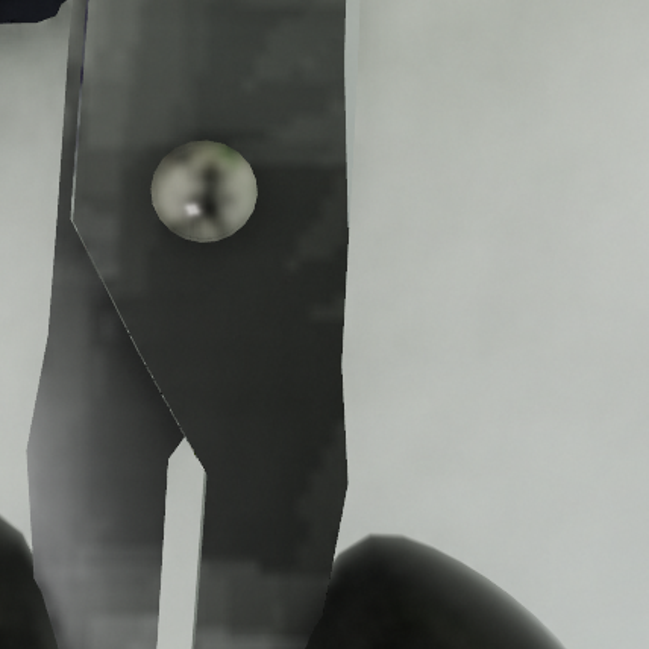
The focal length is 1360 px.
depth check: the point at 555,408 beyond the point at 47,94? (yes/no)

Yes

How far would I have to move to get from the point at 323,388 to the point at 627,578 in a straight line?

Around 0.098m.

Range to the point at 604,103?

Roughly 0.132m from the viewpoint.

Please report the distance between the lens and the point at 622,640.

Maybe 0.165m.

